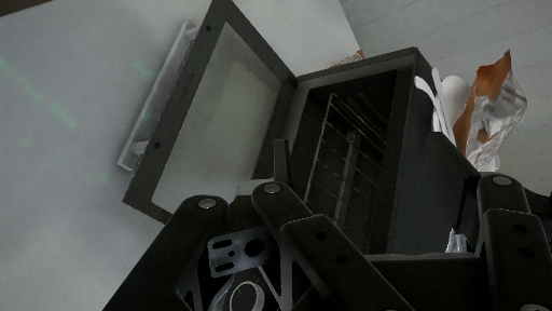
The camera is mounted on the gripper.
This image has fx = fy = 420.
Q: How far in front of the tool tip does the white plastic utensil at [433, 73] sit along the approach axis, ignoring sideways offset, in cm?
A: 29.8 cm
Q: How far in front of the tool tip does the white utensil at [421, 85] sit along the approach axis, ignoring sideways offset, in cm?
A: 26.8 cm
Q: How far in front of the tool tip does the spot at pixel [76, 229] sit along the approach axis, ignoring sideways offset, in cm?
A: 17.6 cm
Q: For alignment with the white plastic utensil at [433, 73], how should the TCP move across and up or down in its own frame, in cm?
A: right 14.6 cm / down 4.8 cm
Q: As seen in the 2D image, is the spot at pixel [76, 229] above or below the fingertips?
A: below
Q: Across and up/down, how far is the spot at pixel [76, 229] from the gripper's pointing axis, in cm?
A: left 21.6 cm / down 16.1 cm
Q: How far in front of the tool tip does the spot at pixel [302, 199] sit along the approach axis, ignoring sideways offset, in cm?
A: 33.1 cm
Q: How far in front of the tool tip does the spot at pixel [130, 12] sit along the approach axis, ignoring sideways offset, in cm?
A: 34.1 cm
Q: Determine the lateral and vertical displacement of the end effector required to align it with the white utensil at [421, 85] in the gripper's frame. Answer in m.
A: right 0.122 m / down 0.052 m
